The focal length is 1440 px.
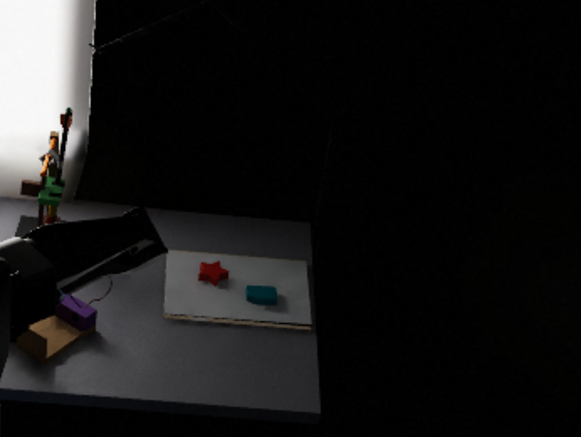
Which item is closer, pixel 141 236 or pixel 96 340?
pixel 141 236

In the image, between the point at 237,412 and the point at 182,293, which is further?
the point at 182,293

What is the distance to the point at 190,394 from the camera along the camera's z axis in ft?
8.654

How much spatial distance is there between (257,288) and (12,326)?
2.620ft

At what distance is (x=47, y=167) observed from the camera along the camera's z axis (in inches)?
108.99

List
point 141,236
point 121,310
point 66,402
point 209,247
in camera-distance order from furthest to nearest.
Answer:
1. point 209,247
2. point 121,310
3. point 66,402
4. point 141,236

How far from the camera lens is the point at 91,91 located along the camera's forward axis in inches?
117.72

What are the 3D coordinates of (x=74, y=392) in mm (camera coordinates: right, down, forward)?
(-392, 317, 2598)

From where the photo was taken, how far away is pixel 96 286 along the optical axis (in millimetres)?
2852

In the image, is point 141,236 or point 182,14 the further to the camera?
point 182,14

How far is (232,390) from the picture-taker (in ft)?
8.731

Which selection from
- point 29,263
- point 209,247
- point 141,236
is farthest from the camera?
point 209,247

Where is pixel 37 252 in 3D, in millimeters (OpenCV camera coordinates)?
(-384, 53, 2165)

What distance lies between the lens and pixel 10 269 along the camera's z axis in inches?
81.04

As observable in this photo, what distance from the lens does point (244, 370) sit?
8.894ft

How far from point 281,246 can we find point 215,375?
443 millimetres

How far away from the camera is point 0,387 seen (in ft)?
8.469

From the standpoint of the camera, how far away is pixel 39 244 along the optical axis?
221.0 cm

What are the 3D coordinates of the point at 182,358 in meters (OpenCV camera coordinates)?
(-0.204, 0.265, 2.713)

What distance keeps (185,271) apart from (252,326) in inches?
7.77

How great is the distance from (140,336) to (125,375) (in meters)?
0.115

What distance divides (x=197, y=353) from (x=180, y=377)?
7.6 cm

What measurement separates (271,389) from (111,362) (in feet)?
0.990
